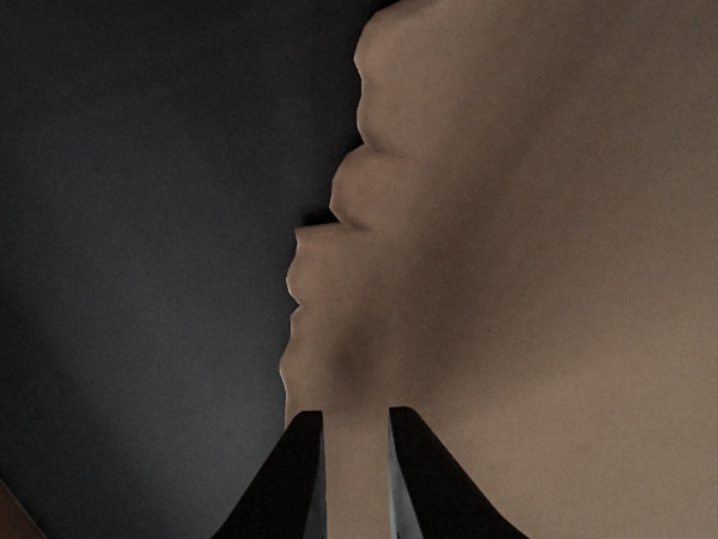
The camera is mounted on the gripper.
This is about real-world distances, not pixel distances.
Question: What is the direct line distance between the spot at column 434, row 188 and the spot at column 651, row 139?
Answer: 23 mm

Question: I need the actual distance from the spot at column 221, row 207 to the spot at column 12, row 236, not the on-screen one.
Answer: 24 mm

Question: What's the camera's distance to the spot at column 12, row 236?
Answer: 105 mm

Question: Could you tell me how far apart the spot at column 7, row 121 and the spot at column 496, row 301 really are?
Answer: 58 mm

